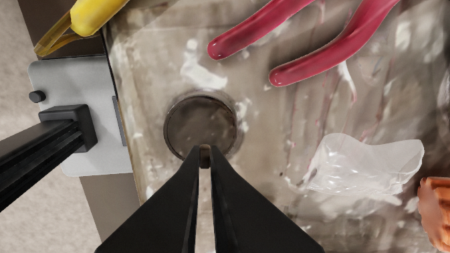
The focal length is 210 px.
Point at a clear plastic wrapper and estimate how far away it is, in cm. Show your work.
Location: (369, 165)
Edges: (363, 195), (367, 144)
Span in pixels = sqrt((367 - 363)^2 + (195 - 144)^2) = 51 px
Real span ≈ 3.8 cm
Distance from the camera = focal length * real span / span in pixels = 210 * 3.8 / 51 = 15.6 cm
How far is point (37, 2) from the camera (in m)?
0.806
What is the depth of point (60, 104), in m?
0.754
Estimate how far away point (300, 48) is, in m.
0.138
